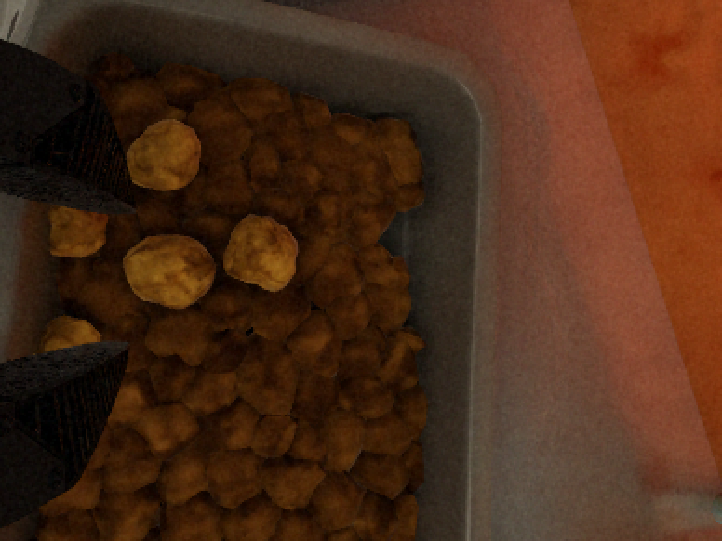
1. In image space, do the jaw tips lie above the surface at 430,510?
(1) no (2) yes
(2) yes
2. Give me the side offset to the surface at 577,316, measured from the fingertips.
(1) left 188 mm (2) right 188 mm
(2) right 188 mm
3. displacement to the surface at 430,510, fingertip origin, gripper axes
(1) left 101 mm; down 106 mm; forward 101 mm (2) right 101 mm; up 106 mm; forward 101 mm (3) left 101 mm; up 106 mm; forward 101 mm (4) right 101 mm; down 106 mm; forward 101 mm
(4) right 101 mm; down 106 mm; forward 101 mm
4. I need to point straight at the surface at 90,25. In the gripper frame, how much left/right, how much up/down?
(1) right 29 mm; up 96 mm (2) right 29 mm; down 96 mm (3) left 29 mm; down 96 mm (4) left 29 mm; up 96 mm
(4) left 29 mm; up 96 mm
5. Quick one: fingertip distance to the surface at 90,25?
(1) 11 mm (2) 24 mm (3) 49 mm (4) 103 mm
(4) 103 mm
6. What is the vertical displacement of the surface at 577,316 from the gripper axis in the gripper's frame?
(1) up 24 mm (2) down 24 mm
(2) down 24 mm
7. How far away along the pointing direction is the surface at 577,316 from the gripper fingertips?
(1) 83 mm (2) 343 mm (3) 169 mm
(3) 169 mm
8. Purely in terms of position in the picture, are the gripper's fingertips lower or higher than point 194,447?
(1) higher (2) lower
(1) higher
